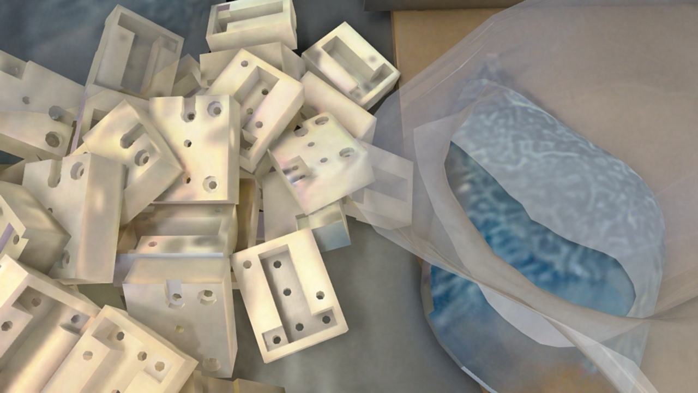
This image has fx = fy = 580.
1. the depth at point 166,76?
about 223 millimeters
2. How long would a straight line from point 50,139 to point 380,292 be?
about 133 millimeters
3. is point 50,139 more distant from the lens than point 15,372
yes
4. Checking: how far is point 166,76 from point 239,362?
about 113 millimeters
5. What is the depth value of point 624,289?
about 210 millimeters
6. Depth to point 291,206, please.
about 204 millimeters
7. Depth to point 380,292, please.
about 235 millimeters
8. What's the camera's distance to point 239,362?
about 225 millimeters
